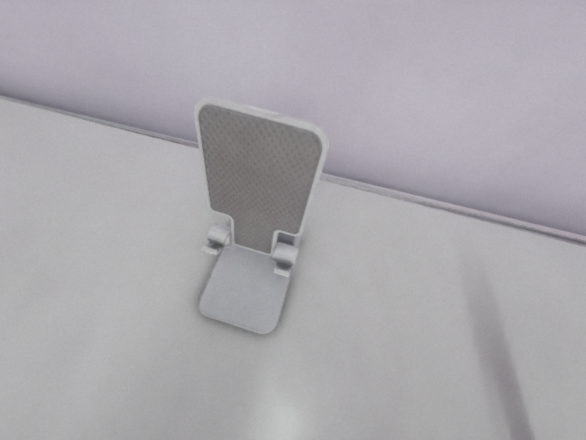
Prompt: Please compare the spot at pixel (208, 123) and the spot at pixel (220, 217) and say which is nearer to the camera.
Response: Of the spot at pixel (208, 123) and the spot at pixel (220, 217), the lower depth value goes to the spot at pixel (208, 123).

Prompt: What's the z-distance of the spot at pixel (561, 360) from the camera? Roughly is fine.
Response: From where the picture was taken, the spot at pixel (561, 360) is about 16 centimeters away.

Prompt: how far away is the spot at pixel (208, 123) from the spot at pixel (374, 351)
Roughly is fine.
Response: The distance from the spot at pixel (374, 351) to the spot at pixel (208, 123) is 20 centimeters.

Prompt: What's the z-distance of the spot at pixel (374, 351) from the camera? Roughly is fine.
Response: The range from the camera to the spot at pixel (374, 351) is 15 centimeters.

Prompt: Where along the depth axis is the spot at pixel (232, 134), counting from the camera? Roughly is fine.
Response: The range from the camera to the spot at pixel (232, 134) is 9 centimeters.

